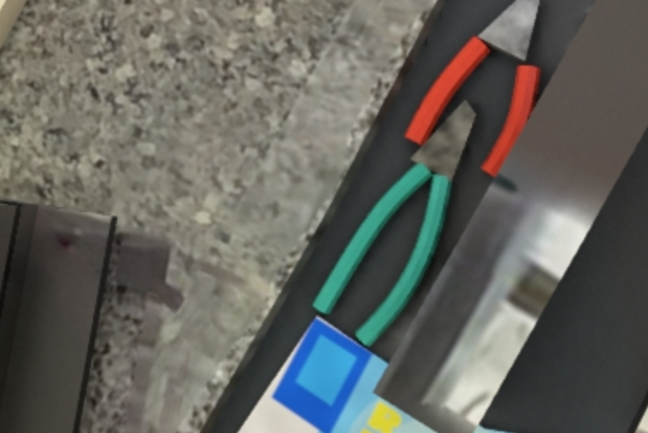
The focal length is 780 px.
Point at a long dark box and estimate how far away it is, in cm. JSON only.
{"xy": [462, 356], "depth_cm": 40.2}
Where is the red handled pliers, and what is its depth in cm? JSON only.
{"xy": [517, 19], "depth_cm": 51.0}
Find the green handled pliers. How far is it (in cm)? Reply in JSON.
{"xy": [447, 163], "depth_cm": 50.9}
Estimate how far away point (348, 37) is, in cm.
51.4
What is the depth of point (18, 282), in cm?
50.5
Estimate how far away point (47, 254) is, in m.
0.51
